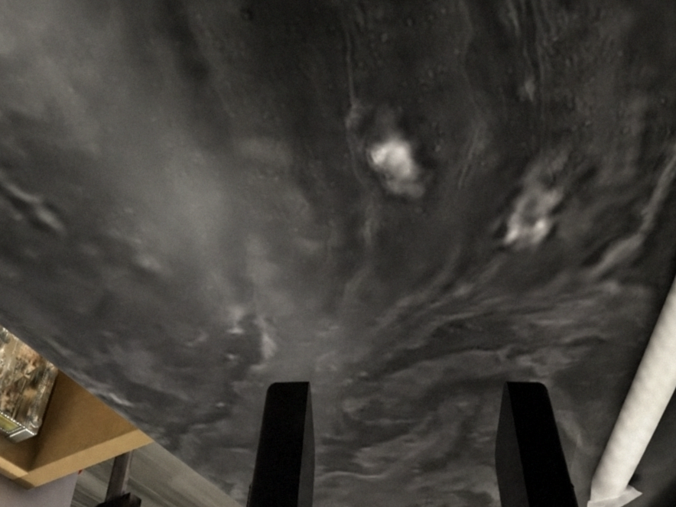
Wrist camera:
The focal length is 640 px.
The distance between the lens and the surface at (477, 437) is 211 mm.
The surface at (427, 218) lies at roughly 148 mm from the camera.
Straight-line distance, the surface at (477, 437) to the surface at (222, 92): 144 mm.
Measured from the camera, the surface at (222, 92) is 124 mm away.
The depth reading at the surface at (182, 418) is 191 mm.
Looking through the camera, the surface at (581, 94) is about 129 mm away.
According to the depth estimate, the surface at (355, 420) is 199 mm from the camera.
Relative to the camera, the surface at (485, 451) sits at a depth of 218 mm.
